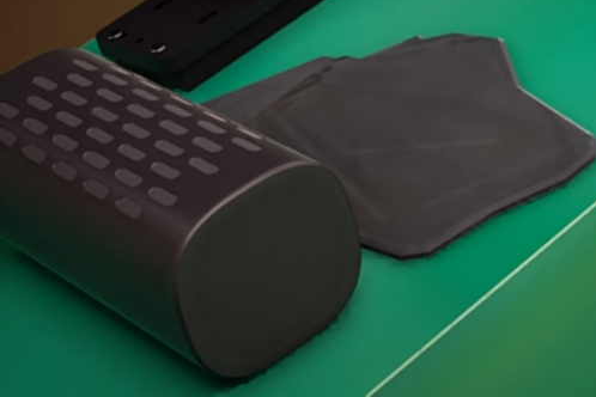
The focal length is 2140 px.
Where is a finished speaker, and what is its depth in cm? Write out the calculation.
Pixel: (189, 195)
Opposite edges: (114, 311), (212, 111)
Span in pixels = sqrt((212 - 114)^2 + (311 - 111)^2) = 223 px
Physical span ≈ 10.1 cm
Depth = focal length * physical span / span in pixels = 2140 * 10.1 / 223 = 96.9 cm
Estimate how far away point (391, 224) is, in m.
1.020
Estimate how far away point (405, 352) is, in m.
0.941
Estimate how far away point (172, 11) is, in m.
1.220
